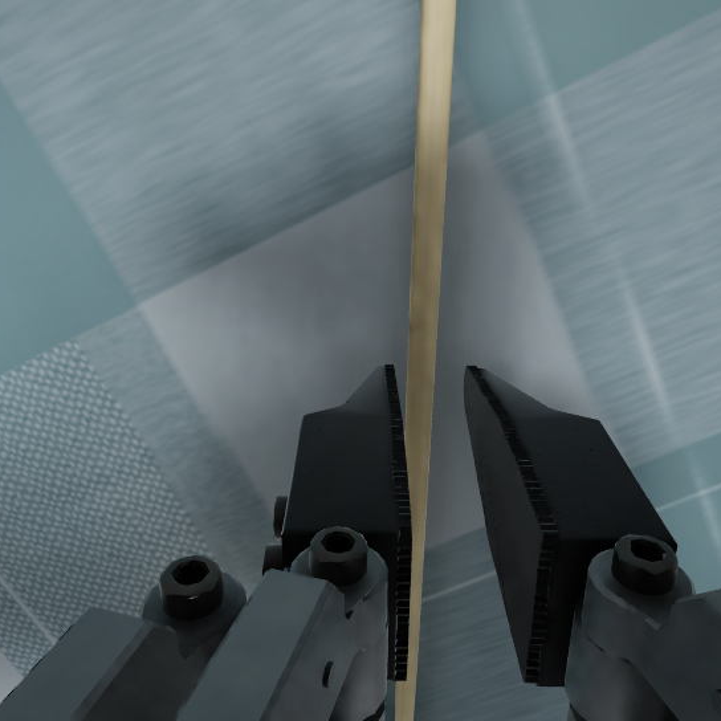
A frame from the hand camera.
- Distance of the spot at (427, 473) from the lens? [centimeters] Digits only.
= 14.5
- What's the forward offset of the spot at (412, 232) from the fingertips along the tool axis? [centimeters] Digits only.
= 0.7
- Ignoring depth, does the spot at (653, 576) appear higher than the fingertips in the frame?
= no
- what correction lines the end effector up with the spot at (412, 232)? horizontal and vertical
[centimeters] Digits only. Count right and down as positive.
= (-0.3, -2.6)
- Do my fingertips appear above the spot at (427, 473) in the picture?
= yes
